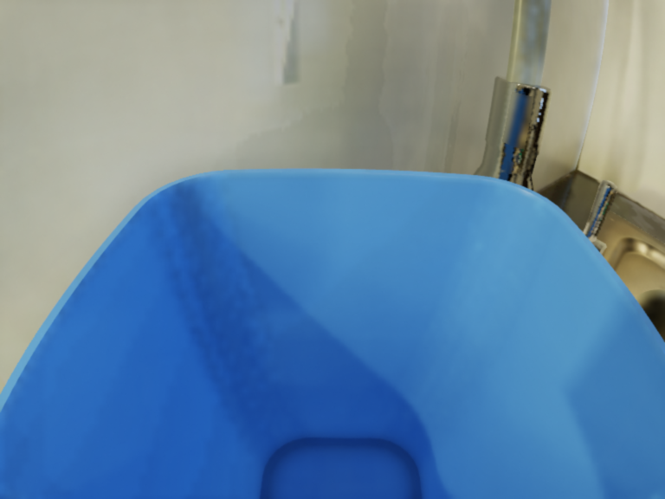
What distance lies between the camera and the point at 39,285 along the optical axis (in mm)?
88

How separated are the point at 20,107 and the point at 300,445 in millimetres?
151

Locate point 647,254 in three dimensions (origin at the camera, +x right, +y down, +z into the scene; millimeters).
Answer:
(315, 5, 240)

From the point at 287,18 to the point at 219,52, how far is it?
0.088 feet

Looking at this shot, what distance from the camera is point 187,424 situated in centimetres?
6.3

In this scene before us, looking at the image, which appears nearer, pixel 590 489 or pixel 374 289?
pixel 590 489

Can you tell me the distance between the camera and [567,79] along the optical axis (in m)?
0.247

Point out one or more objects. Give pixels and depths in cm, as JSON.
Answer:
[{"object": "steel sink tap spout", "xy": [527, 35], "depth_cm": 10.0}, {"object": "steel tap handle", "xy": [598, 211], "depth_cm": 10.7}]

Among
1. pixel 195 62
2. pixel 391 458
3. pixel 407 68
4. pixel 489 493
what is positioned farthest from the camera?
pixel 407 68

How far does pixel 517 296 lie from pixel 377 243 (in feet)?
0.111

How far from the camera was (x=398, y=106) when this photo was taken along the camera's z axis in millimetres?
146

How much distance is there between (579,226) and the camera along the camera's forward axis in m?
0.265

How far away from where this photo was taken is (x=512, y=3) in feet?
0.504

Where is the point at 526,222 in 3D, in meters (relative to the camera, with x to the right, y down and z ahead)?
(0.040, -0.006, 0.063)

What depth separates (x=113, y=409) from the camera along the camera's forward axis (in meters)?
0.041

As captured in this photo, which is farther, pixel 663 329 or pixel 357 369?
pixel 663 329

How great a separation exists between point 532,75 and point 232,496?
0.601ft

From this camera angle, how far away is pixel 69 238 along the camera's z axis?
89 mm
